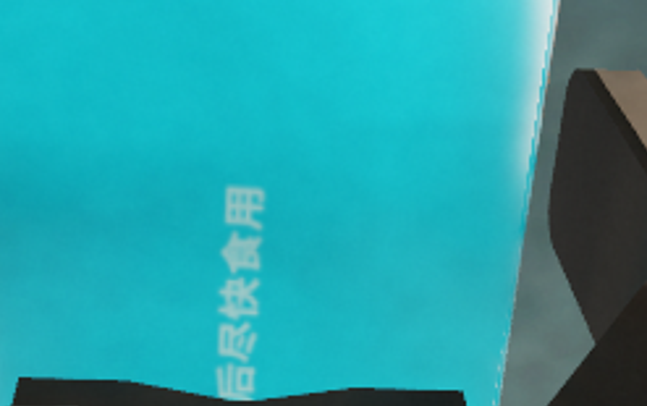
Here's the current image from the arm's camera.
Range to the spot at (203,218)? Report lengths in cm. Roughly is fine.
13 cm
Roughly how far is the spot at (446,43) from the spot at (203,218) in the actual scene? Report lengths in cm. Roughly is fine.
3 cm
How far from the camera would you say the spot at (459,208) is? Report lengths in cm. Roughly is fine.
13 cm
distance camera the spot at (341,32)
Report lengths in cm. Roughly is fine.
12 cm
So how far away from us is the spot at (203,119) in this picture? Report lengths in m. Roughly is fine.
0.12 m
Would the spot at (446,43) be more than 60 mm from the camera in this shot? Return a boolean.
true
